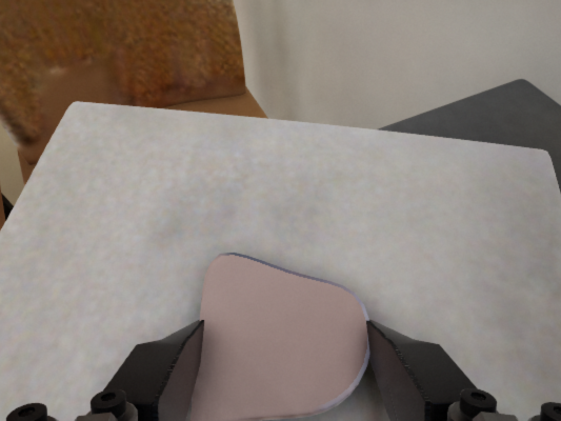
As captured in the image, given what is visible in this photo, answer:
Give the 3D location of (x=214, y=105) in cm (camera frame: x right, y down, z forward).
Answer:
(-12.5, -19.7, 77.3)

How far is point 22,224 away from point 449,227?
176mm

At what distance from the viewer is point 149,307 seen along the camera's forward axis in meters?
0.149

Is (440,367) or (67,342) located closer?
(440,367)

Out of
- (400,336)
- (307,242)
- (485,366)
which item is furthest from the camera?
(307,242)

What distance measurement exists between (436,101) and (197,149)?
14.46 inches

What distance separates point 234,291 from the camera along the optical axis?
144 millimetres

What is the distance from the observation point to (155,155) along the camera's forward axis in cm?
18.9

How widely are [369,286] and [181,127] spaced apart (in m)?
0.115

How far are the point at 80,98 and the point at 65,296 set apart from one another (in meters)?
0.629

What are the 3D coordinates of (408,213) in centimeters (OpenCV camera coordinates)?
(5.4, 0.1, 17.4)

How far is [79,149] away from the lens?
7.50 inches

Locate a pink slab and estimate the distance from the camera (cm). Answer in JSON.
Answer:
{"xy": [299, 322], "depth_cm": 13.8}

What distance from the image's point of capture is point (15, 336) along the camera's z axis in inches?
5.59

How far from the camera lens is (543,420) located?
0.073 meters

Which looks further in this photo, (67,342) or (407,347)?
(67,342)

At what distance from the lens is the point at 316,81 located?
716mm

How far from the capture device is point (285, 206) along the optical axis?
0.174m
